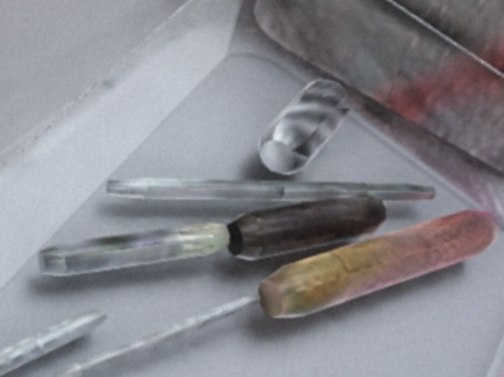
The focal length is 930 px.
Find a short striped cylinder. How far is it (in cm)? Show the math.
Pixel: (293, 145)
Edge pixels: (284, 109), (324, 144)
Apparent size = √((324 - 284)² + (144 - 109)²) = 53 px
Physical size ≈ 1.4 cm
Depth = focal length × physical size / apparent size = 930 × 1.4 / 53 = 24.6 cm
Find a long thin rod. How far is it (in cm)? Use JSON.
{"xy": [308, 192], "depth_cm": 23.0}
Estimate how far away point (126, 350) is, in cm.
18.5
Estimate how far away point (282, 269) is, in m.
0.201
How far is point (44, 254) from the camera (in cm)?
19.3
